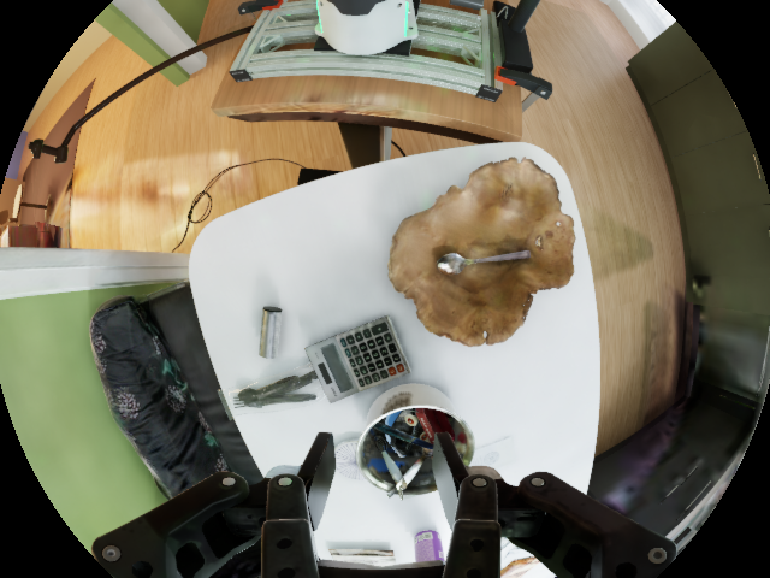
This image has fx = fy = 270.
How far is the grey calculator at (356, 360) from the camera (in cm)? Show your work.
Actual size ~ 14.3 cm
Edges: (316, 376), (400, 343)
Size in pixels = sqrt((400 - 316)**2 + (376 - 343)**2) = 90 px
Depth = focal length * actual size / size in pixels = 270 * 14.3 / 90 = 42.9 cm
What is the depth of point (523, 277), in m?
0.393
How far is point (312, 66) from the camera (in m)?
0.357
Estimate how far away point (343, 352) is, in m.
0.419
